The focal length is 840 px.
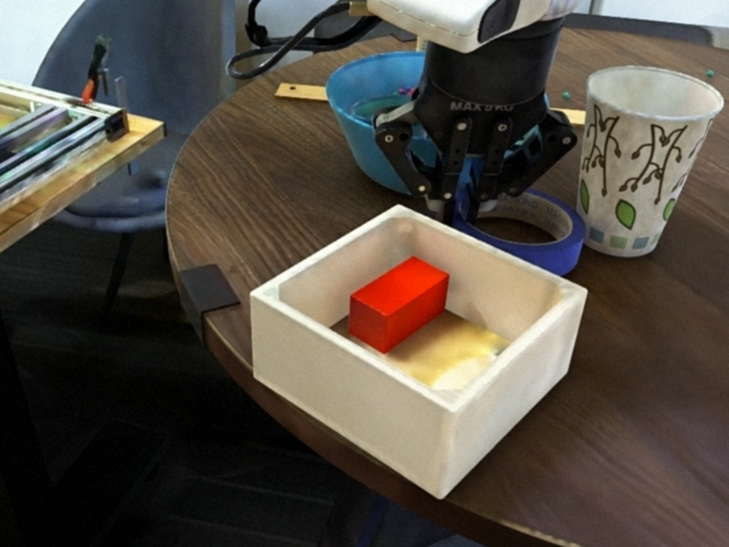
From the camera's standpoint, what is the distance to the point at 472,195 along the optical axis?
56.5cm

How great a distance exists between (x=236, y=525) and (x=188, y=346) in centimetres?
57.7

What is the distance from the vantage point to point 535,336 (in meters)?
0.425

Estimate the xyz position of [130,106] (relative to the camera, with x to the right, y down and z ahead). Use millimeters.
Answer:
(-591, -421, 2099)

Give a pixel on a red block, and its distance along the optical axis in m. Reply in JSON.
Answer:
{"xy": [401, 301], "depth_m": 0.485}

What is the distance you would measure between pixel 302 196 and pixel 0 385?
0.813m

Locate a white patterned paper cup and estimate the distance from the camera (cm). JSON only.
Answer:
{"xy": [622, 180], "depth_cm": 56.3}

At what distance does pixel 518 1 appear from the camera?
416mm

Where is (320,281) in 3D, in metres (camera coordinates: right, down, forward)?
(-0.025, 0.005, 0.480)

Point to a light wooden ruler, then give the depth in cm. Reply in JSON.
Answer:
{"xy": [289, 94], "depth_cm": 79.8}

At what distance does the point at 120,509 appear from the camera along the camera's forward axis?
1539 millimetres

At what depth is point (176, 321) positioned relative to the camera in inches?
85.59

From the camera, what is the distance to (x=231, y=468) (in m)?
1.769

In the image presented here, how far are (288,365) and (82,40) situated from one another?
1.707m

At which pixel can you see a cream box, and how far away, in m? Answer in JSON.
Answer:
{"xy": [510, 341], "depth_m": 0.506}

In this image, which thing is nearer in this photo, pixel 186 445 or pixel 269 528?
pixel 269 528

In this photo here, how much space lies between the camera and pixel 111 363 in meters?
2.032

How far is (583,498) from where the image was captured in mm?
419

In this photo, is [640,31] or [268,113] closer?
[268,113]

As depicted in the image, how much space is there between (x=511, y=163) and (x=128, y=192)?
137.2cm

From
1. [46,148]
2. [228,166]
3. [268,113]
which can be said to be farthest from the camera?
[46,148]
